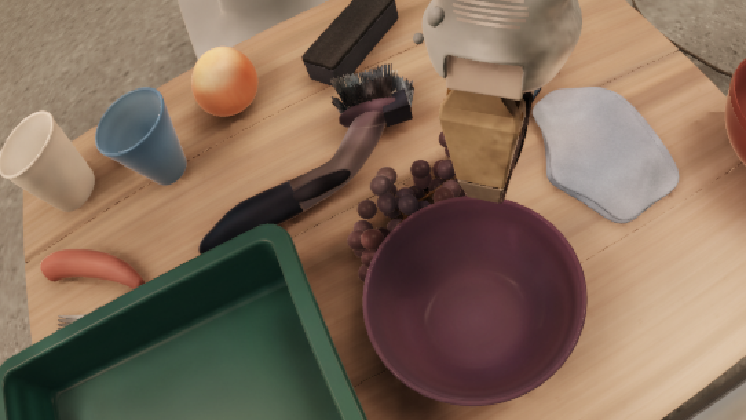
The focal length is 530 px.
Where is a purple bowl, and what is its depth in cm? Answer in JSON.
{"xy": [465, 333], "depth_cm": 41.5}
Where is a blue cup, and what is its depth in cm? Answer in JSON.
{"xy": [141, 148], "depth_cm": 43.6}
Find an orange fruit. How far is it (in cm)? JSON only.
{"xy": [237, 86], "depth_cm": 51.4}
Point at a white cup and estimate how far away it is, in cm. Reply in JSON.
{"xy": [32, 167], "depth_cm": 43.0}
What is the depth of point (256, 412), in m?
0.402
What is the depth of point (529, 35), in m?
0.236
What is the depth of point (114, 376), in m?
0.424
